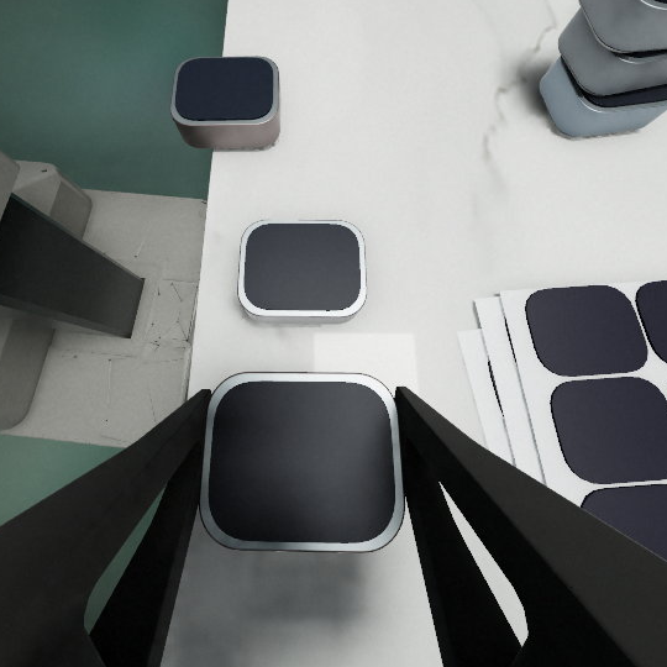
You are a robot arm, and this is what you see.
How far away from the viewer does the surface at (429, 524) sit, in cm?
9.4 cm

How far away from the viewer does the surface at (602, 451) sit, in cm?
16.9 cm

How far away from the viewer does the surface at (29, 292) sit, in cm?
36.7 cm

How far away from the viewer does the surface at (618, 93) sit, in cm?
17.9 cm

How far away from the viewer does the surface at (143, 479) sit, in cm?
6.7 cm

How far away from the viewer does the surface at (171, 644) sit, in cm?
14.7 cm

